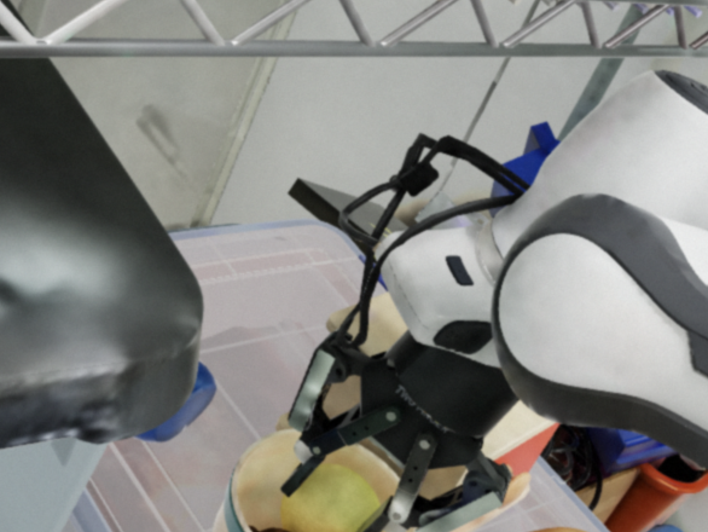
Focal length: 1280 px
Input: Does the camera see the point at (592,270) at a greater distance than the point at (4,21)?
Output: yes
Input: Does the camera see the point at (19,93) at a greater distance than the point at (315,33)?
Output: no
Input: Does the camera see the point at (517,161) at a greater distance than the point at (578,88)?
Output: no
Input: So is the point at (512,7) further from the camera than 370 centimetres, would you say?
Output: no
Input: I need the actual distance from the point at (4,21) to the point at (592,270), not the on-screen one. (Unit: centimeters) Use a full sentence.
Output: The direct distance between the point at (4,21) and the point at (592,270) works out to 27 centimetres.
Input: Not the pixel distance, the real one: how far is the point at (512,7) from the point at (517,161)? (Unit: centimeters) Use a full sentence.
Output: The real-world distance between the point at (512,7) and the point at (517,161) is approximately 46 centimetres.
